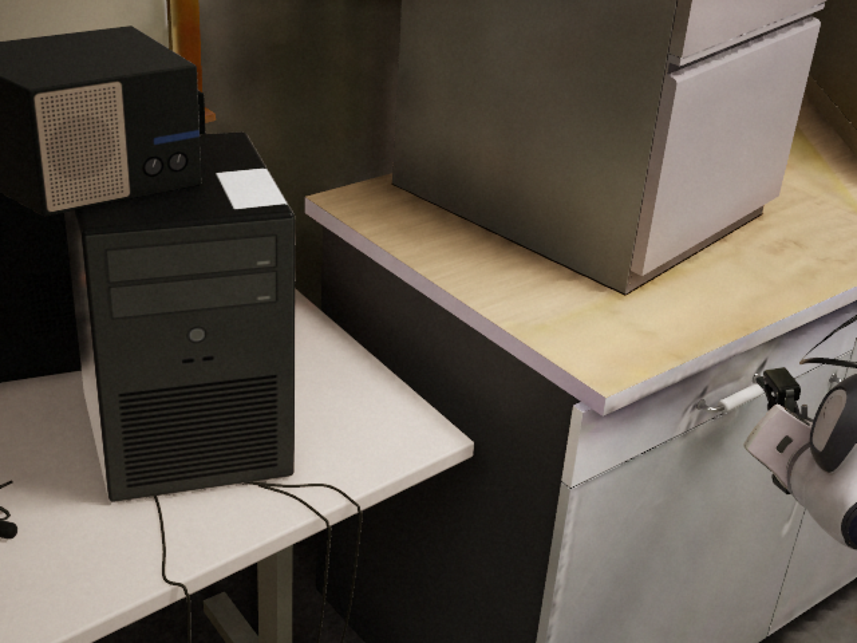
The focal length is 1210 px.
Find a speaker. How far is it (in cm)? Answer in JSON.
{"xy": [87, 85], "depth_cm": 124.1}
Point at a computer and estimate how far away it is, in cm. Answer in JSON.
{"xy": [176, 393], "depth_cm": 141.1}
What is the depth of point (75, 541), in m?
1.414
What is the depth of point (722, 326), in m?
1.615
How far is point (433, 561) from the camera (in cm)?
190.7
